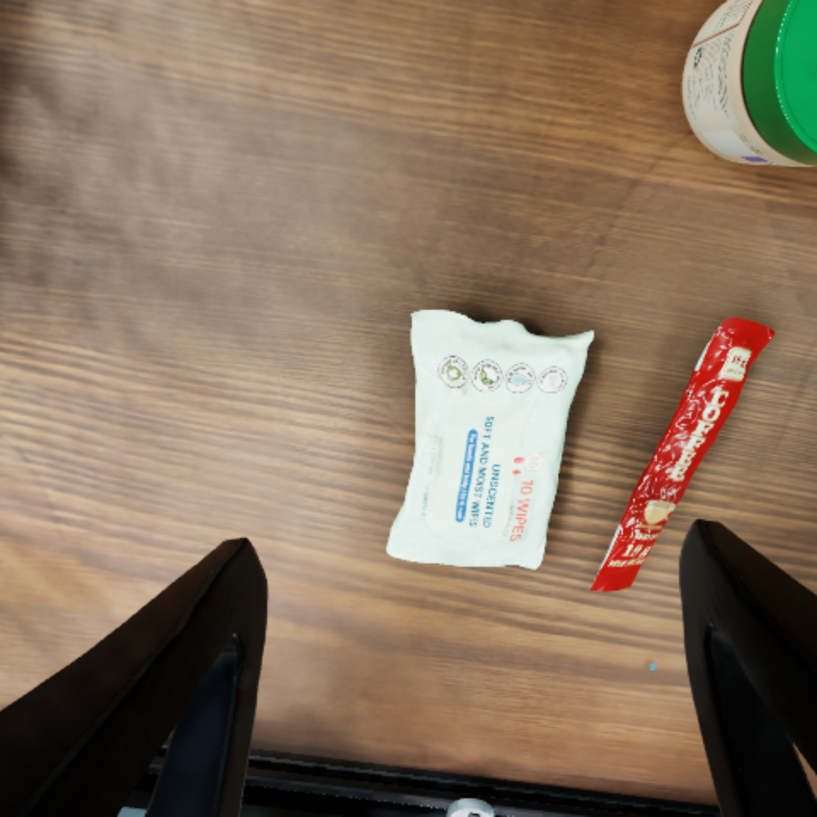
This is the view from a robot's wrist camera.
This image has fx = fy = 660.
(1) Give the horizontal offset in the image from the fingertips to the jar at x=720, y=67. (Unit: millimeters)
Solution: 92mm right
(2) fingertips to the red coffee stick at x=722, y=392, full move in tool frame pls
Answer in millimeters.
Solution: 124mm right, 78mm down, 187mm forward
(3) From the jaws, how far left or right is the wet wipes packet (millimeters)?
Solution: 8mm right
